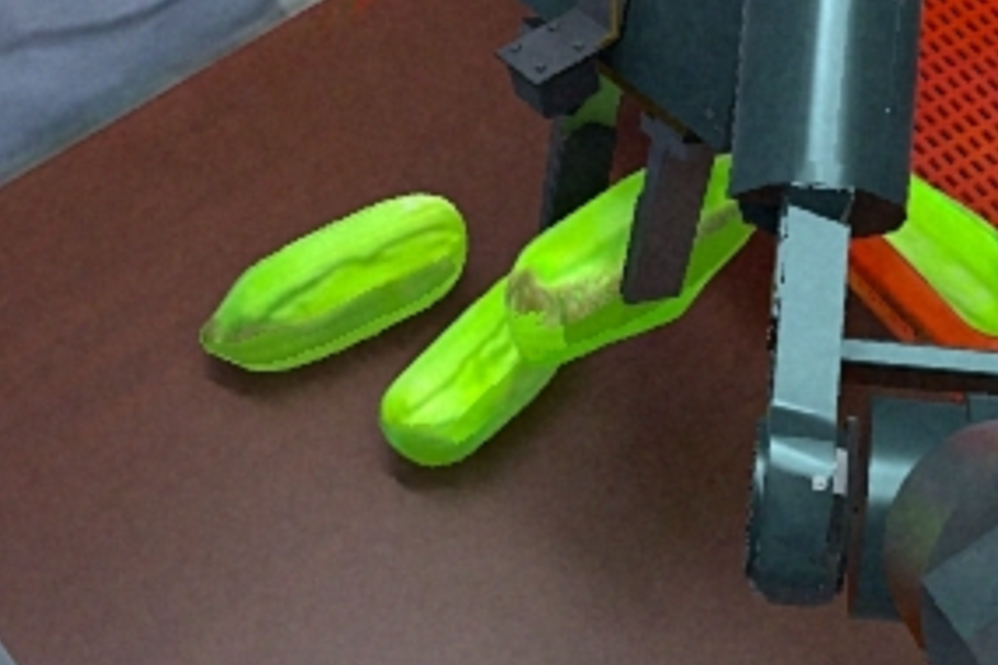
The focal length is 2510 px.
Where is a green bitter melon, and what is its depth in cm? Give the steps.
Location: (281, 295)
Endpoints: (207, 347), (465, 226)
Span in pixels = sqrt((465 - 207)^2 + (347 - 226)^2) = 285 px
Actual span ≈ 11.9 cm
Distance from the camera = focal length * actual span / span in pixels = 2510 * 11.9 / 285 = 104.8 cm
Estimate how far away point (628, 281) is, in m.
0.903
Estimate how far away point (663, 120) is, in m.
0.860
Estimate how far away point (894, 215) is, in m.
0.730
